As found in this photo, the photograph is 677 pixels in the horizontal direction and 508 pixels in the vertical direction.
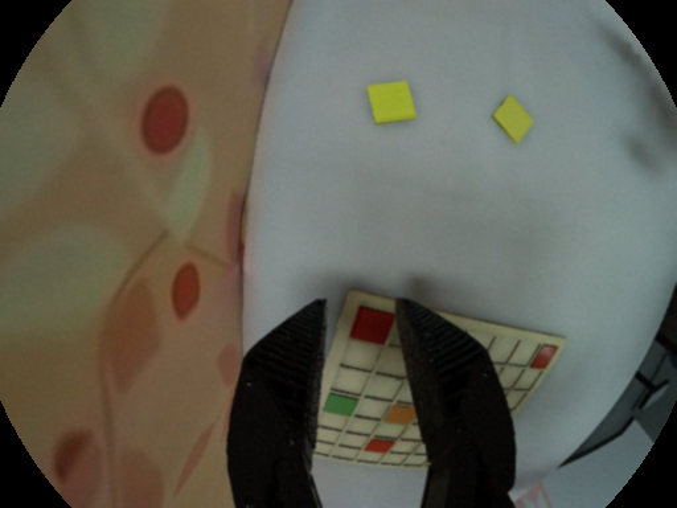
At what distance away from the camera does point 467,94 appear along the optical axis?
4.99 inches

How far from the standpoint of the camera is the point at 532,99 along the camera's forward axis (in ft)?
0.393

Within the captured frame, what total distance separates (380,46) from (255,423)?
7.87 inches

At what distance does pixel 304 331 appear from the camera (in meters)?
0.097

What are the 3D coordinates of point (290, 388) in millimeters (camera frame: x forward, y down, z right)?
(76, 45, -16)

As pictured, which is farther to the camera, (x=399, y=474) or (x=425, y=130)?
(x=399, y=474)

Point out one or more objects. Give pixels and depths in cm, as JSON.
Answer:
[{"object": "orange tile", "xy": [402, 416], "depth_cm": 19.1}, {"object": "red tile", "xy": [373, 331], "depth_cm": 16.9}, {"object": "yellow tile", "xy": [517, 123], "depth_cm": 12.4}]

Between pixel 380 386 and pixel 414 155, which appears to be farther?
pixel 380 386

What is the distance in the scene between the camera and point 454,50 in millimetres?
118

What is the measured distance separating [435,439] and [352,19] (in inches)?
8.95

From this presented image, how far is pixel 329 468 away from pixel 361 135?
0.355 metres

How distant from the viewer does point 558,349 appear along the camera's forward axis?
0.540ft

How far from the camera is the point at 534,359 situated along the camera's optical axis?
167 mm

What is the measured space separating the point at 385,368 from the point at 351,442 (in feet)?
0.373

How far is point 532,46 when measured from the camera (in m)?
0.106

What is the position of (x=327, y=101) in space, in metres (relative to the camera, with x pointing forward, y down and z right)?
(0.137, -0.094, -0.007)

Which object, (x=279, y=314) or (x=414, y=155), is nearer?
(x=414, y=155)

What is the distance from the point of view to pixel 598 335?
6.42 inches
